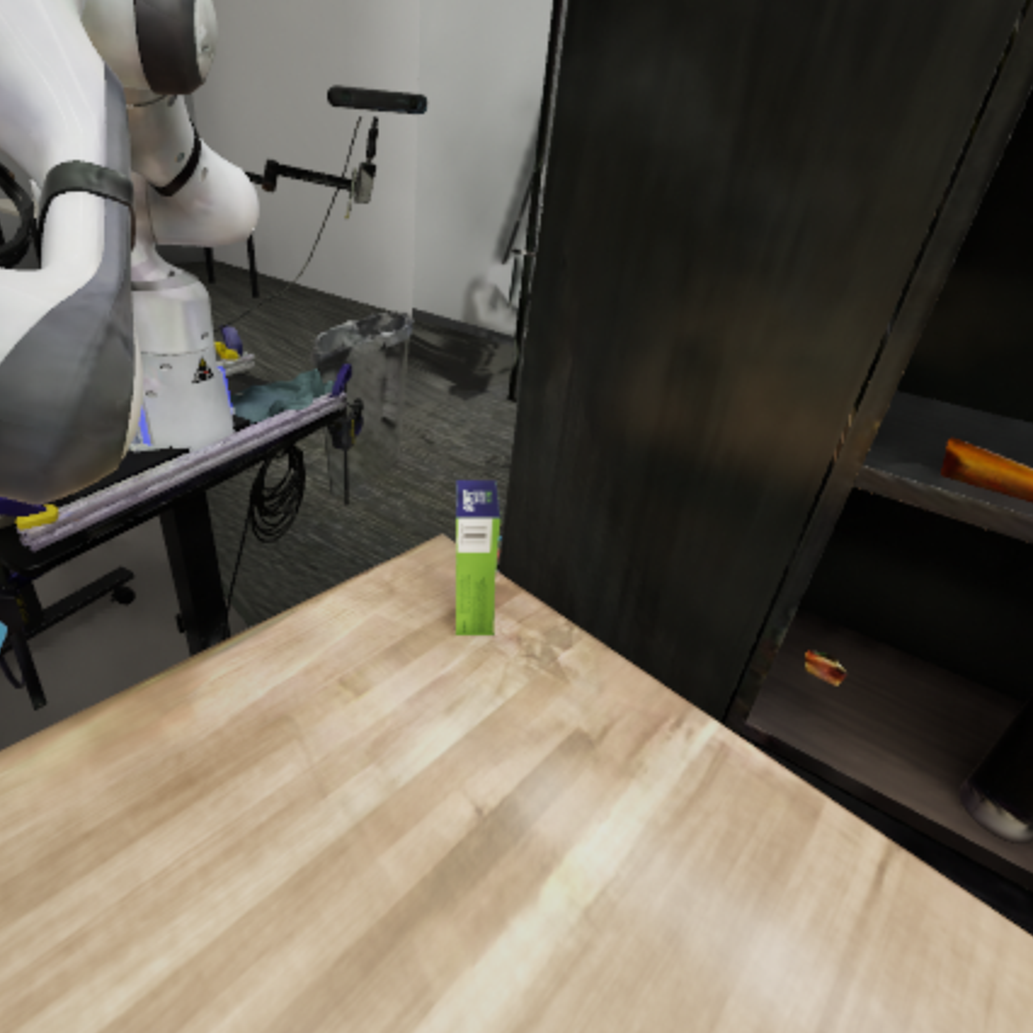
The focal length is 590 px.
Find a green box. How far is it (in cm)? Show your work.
Pixel: (483, 571)
Edges: (477, 480), (477, 635)
Size in pixels = 635 − 480 = 155 px
True size ≈ 14.1 cm
Distance from the camera = focal length × true size / size in pixels = 590 × 14.1 / 155 = 53.7 cm
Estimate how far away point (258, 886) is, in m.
0.345
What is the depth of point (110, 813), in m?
0.375
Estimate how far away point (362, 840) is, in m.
0.372
